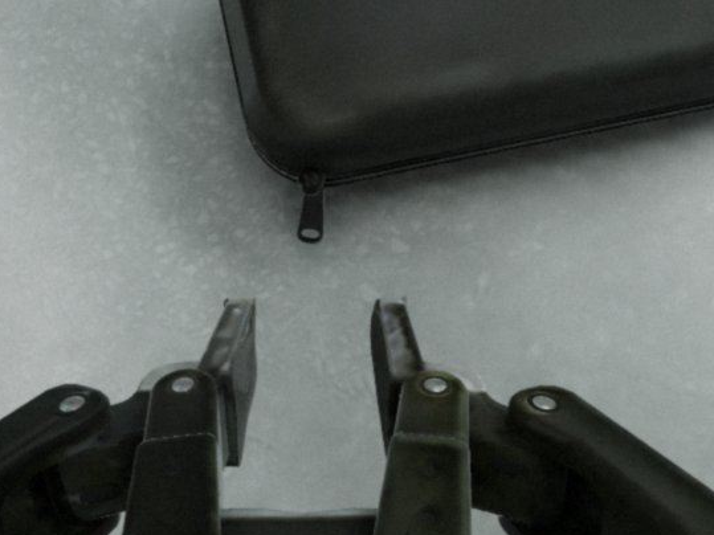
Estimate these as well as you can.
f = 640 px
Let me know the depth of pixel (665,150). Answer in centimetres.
26.2 cm.
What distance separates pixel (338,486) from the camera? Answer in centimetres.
23.3 cm.
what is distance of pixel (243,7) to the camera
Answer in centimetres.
20.0 cm.
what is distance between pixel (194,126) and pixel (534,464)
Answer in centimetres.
18.7 cm.
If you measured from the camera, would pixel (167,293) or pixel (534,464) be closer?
Pixel (534,464).
